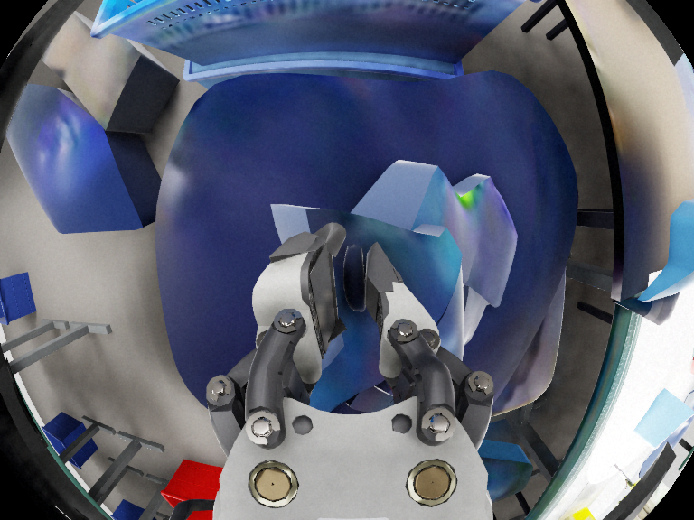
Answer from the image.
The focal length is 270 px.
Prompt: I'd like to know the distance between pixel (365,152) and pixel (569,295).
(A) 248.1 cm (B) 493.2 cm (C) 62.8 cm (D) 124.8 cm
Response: D

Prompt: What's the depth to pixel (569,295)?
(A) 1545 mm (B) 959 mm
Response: B

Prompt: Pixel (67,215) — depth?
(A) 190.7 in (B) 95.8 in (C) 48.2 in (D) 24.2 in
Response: D

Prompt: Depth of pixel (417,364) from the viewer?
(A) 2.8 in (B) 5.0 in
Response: A

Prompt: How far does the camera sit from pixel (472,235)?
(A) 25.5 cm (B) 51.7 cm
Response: A

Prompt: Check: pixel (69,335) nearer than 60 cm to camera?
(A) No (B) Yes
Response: A

